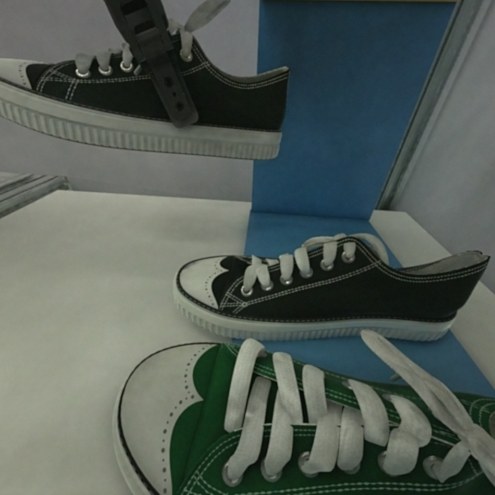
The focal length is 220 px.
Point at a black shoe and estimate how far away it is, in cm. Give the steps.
Position in the image: (419, 308)
Edge pixels: (172, 287), (475, 287)
Size in the image = 475 - 172 = 303 px
Real size ≈ 23.7 cm
Distance from the camera = focal length × real size / size in the image = 220 × 23.7 / 303 = 17.2 cm
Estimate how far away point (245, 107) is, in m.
0.20
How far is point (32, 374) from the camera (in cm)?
17.5
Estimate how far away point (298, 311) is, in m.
0.18
